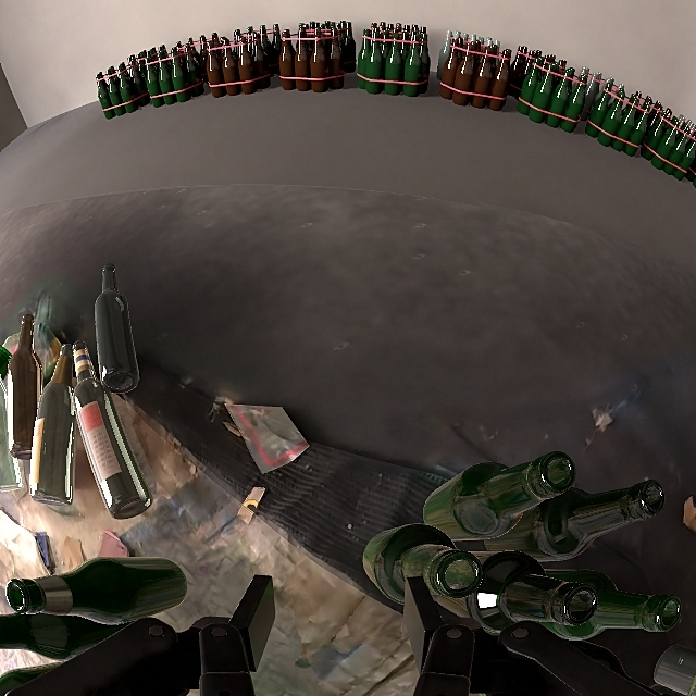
> Quick one: depth of the dark glass bottle at (112, 325)? Spell it out.
forty-seven centimetres
> At what distance from the camera does the green glass bottle at (469, 497) appear? Spell it out.
twenty-six centimetres
> What's the depth to the point at (407, 610)? Spell it out.
eleven centimetres
> Depth order question: does the flattened grey wrapper at (272, 424) come after the point at (651, 139) going away from the camera?
no
> Let me know the depth of the point at (319, 44). Spell it out.
ninety-five centimetres
> Tell me which of the point at (109, 547) and the point at (413, 47) is more distant from the lens.
the point at (413, 47)
